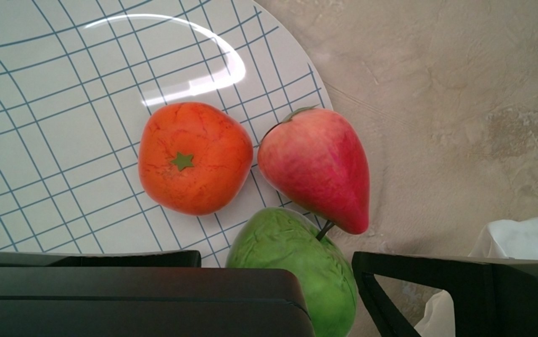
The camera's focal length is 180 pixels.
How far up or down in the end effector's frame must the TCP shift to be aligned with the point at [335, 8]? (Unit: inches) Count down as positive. -7.0
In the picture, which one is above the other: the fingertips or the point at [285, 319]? the fingertips
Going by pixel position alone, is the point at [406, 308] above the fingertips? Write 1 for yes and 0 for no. 0
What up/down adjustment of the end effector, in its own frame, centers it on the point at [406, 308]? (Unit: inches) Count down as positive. 2.5
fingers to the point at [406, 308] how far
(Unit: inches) 5.6
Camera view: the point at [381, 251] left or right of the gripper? right
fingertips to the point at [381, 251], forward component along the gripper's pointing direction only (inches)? 1.9
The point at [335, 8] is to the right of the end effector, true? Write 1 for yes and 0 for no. 1
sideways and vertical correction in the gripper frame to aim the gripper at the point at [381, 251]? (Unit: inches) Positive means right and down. 3.6, 0.5
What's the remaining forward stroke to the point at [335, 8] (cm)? 2.9
